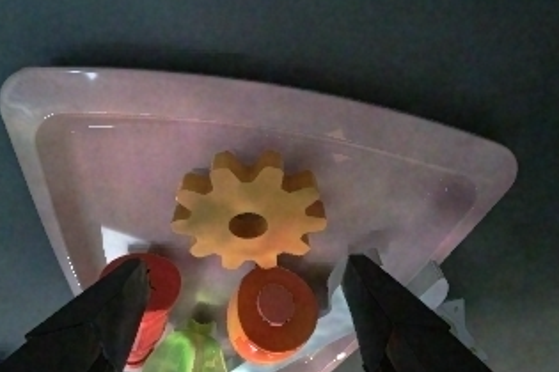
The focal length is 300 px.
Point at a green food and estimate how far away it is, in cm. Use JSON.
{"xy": [199, 351], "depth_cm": 15.2}
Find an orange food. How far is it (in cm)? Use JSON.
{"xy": [283, 326], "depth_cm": 11.9}
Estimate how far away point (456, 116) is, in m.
0.093
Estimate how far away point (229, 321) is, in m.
0.126
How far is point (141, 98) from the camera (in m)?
0.077
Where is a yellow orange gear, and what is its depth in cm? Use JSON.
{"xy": [210, 201], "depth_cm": 10.0}
